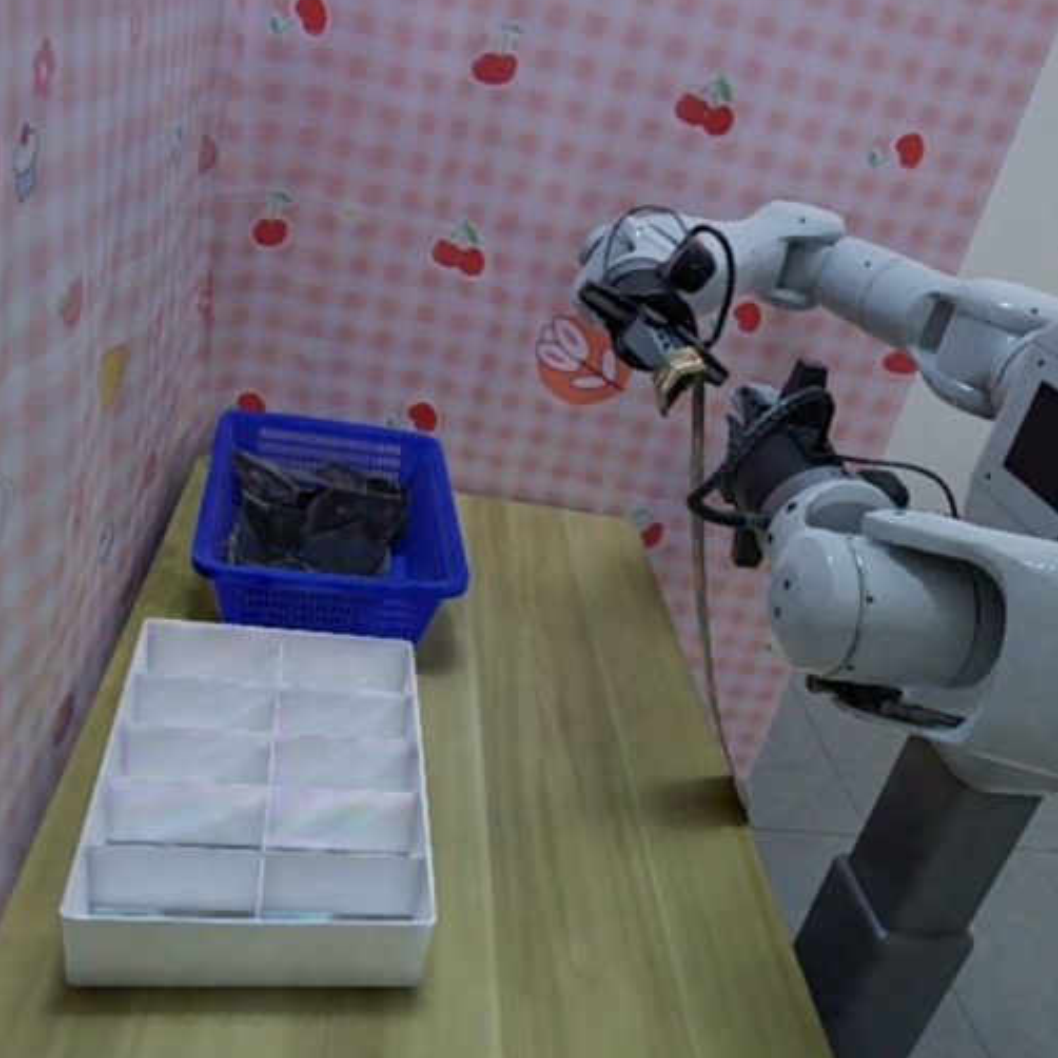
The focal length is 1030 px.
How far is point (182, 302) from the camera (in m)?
1.113
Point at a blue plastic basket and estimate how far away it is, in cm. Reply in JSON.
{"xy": [412, 572], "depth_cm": 118.8}
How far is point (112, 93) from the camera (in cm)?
69.6
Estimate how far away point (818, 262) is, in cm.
118.0
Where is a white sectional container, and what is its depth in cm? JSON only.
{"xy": [302, 772], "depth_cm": 86.9}
